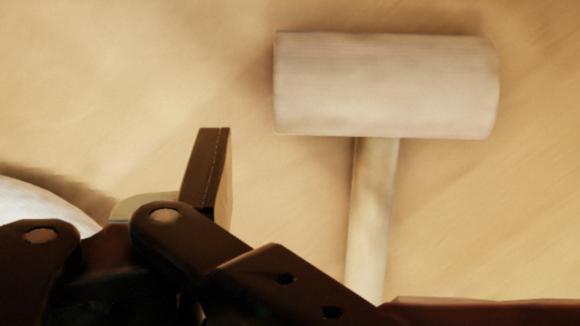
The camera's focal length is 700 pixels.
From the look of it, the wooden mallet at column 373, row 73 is 0.19 m from the camera.
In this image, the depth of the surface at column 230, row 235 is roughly 0.11 m.
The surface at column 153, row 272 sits 0.11 m from the camera.
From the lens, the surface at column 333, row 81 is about 0.19 m away.
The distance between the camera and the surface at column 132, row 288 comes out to 0.11 m.
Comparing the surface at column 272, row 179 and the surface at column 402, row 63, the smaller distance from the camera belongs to the surface at column 402, row 63.
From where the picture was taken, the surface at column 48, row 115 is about 0.22 m away.
